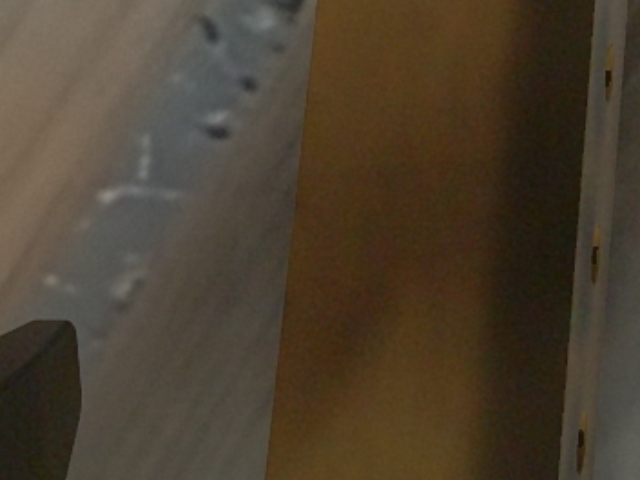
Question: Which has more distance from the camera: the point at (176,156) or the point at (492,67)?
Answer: The point at (176,156).

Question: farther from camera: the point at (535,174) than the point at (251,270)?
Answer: No.

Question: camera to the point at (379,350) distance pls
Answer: 14.9 cm.

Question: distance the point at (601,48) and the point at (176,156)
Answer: 9.0 cm.

